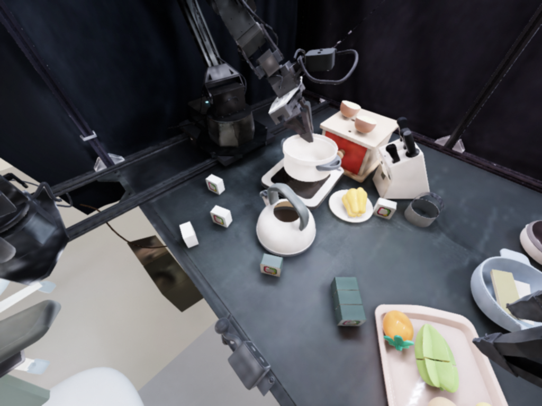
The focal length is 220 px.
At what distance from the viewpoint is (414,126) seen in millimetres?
698

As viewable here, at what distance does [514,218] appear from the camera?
1.619 ft

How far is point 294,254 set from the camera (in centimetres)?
42.8

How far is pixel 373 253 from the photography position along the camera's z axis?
438mm

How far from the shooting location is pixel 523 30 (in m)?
0.439

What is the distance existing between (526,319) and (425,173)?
32.8 centimetres

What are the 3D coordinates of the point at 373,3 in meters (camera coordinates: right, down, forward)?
(0.284, -0.553, 0.610)

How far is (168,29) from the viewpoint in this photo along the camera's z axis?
59.2cm

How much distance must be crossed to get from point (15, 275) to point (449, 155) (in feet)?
3.402

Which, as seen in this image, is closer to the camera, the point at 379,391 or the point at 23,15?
the point at 379,391

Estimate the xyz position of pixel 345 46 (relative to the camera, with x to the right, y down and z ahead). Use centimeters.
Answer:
(24.4, -51.3, 72.2)

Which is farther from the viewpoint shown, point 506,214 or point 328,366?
point 506,214

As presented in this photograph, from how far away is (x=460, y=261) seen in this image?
1.394 feet

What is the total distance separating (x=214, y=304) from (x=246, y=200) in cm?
24.1

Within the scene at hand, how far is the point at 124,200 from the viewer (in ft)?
1.680

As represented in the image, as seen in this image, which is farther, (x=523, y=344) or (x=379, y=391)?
(x=379, y=391)

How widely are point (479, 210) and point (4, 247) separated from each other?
2.839 ft
